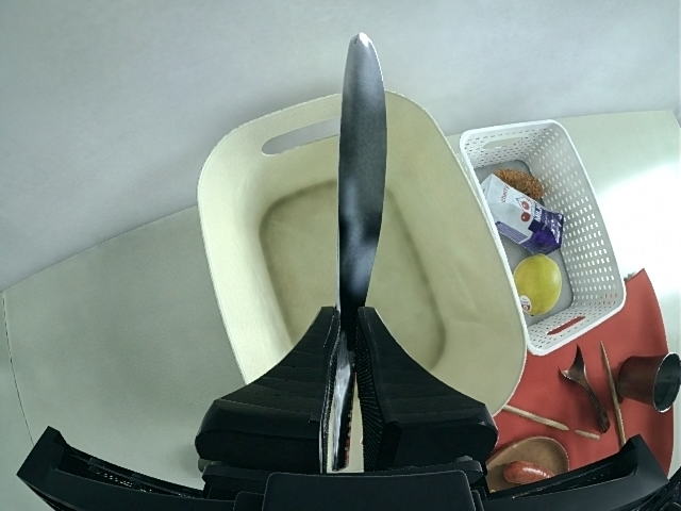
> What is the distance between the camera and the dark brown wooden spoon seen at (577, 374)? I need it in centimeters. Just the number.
29.7
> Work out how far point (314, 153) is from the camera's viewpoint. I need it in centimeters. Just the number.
27.9
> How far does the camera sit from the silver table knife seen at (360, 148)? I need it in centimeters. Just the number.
9.6
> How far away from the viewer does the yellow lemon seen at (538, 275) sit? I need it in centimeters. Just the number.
27.9
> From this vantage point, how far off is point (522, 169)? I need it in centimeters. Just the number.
35.7
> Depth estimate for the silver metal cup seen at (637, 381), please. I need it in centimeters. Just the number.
26.1
